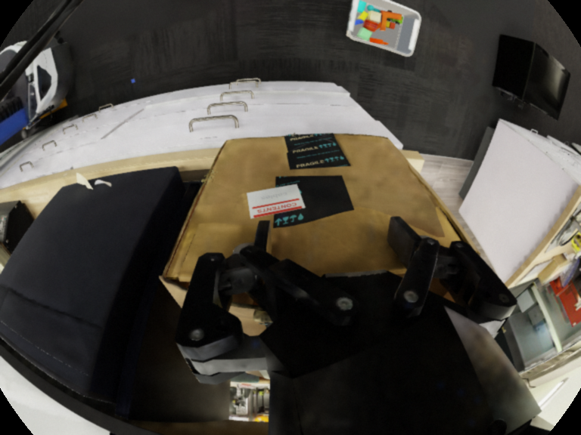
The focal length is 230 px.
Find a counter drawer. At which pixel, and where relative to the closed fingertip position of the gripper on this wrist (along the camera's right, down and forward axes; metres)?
(161, 109), offset (-0.465, -0.369, 0.471)

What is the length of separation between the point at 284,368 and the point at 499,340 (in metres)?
0.253

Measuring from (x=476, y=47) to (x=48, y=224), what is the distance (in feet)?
6.095

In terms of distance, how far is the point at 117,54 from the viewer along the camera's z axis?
2.559ft

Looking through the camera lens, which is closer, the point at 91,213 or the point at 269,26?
the point at 91,213

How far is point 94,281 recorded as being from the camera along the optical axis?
0.557 ft

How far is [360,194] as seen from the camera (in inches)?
8.31

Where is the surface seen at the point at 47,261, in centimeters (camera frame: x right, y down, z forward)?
(-31.7, 5.8, 17.9)

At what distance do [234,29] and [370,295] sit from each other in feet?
3.933

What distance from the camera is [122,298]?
17.9cm

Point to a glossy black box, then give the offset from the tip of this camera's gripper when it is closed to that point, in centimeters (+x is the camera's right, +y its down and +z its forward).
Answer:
(512, 83), offset (125.6, -78.1, 56.0)

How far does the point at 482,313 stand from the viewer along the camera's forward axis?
0.069m

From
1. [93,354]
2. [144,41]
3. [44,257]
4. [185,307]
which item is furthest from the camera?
[144,41]

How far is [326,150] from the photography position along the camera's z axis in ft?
0.900

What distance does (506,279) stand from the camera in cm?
98.0

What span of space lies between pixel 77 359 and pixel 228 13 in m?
1.242

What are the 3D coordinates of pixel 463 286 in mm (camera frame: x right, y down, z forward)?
(93, 37, 97)

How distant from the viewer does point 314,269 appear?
0.479 feet

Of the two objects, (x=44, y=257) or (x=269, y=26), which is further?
(x=269, y=26)
